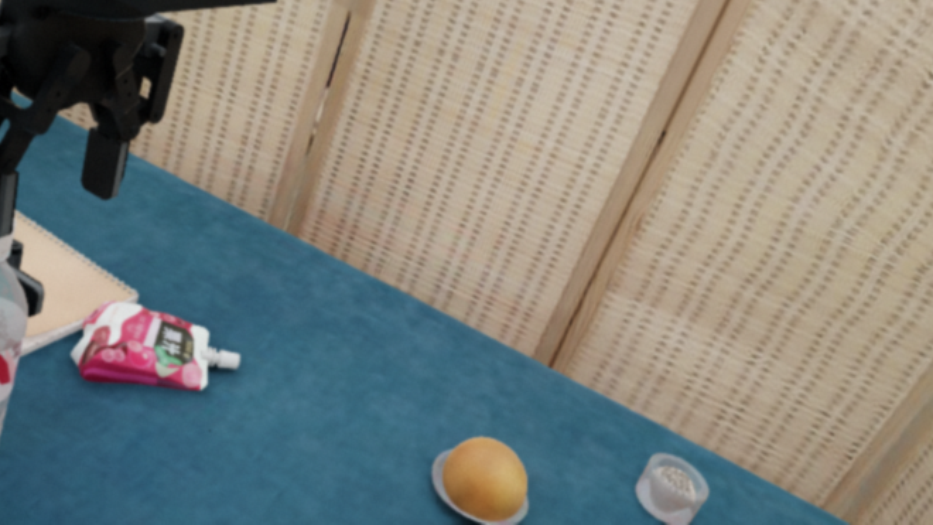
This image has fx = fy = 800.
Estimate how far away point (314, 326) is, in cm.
86.2
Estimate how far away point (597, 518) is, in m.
0.738
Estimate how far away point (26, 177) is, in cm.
93.8
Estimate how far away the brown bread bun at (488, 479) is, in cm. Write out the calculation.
Physical size ~ 7.4 cm
Endpoints: (445, 458), (524, 497)
Size in pixels = sqrt((524 - 445)**2 + (497 - 458)**2) = 88 px
Depth = focal length * physical size / size in pixels = 800 * 7.4 / 88 = 67.3 cm
